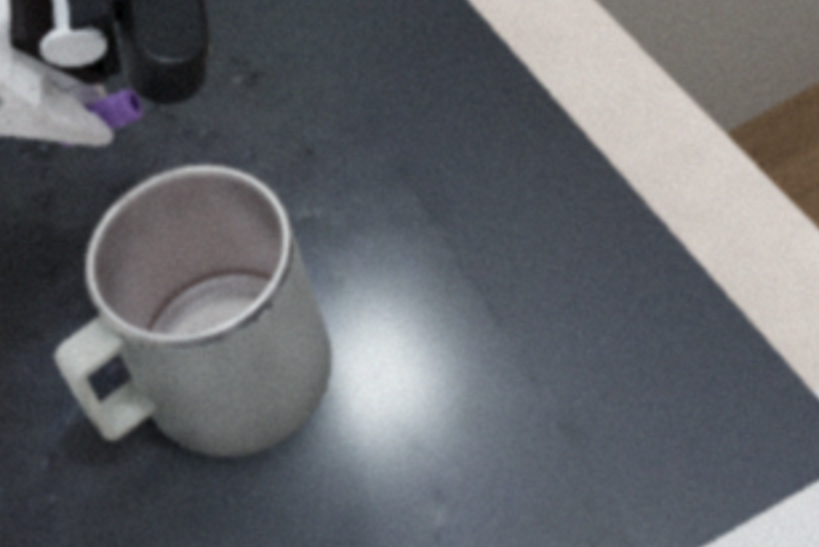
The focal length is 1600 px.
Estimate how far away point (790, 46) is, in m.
1.603
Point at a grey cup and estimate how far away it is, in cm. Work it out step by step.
Pixel: (196, 364)
Opposite edges: (136, 185), (229, 455)
Span in pixels = sqrt((229 - 136)^2 + (455 - 185)^2) = 286 px
Actual span ≈ 12.5 cm
Distance from the camera = focal length * actual span / span in pixels = 1600 * 12.5 / 286 = 69.9 cm
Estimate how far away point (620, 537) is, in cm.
64.5
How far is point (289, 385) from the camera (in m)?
0.682
